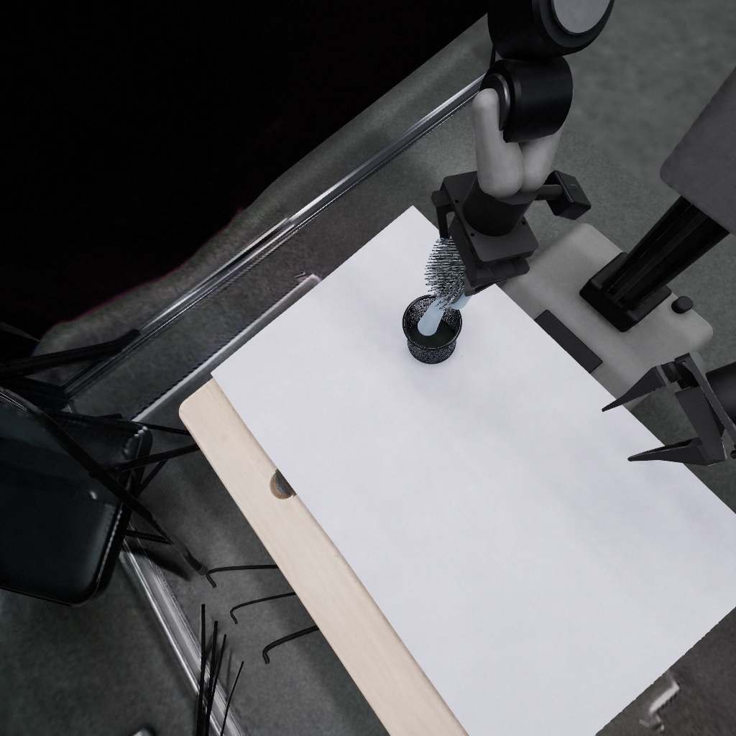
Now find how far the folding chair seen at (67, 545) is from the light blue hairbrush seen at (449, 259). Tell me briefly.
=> 105.2 cm
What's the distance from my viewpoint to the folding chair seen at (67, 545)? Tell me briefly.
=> Depth: 97.6 cm.
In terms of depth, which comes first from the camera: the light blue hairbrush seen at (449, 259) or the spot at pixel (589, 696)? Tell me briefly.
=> Going with the light blue hairbrush seen at (449, 259).
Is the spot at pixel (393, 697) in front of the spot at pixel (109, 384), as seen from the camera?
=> Yes
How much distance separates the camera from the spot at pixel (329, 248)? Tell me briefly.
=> 154.5 cm, roughly.
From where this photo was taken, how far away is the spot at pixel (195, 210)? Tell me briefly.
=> 138.2 cm from the camera.
